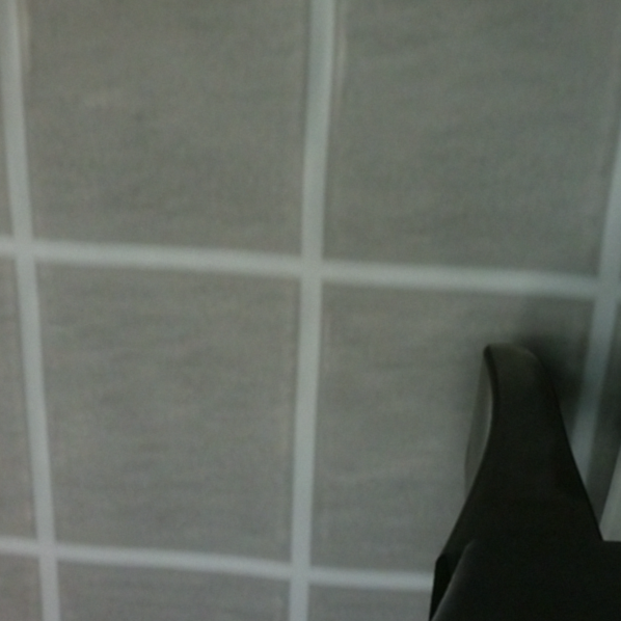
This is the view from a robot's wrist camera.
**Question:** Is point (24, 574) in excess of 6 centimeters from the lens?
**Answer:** yes

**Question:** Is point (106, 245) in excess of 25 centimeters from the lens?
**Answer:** no

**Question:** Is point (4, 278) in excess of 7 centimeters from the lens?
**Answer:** yes

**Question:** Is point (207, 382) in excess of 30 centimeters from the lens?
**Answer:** no

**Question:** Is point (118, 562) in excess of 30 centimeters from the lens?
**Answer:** no

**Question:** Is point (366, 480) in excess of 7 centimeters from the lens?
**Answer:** yes

